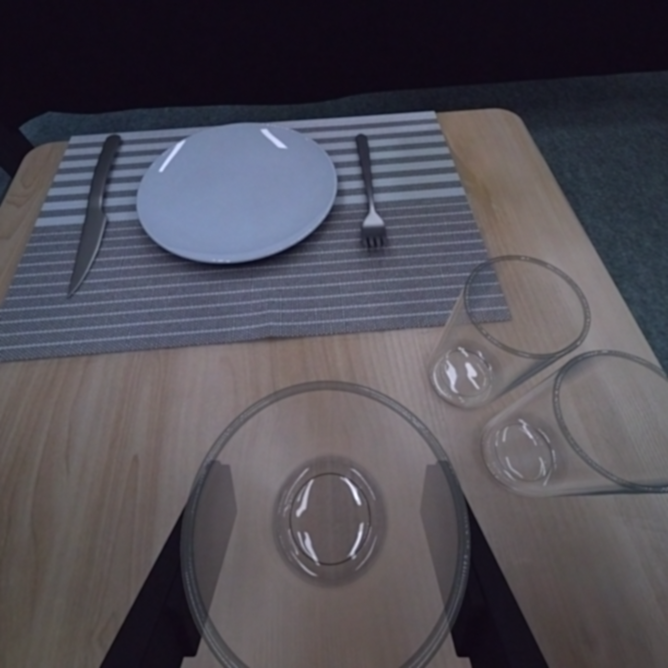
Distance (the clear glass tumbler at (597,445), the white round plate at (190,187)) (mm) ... 416
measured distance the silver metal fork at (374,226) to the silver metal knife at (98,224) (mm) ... 281
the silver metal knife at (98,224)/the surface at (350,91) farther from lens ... surface at (350,91)
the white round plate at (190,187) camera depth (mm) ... 371
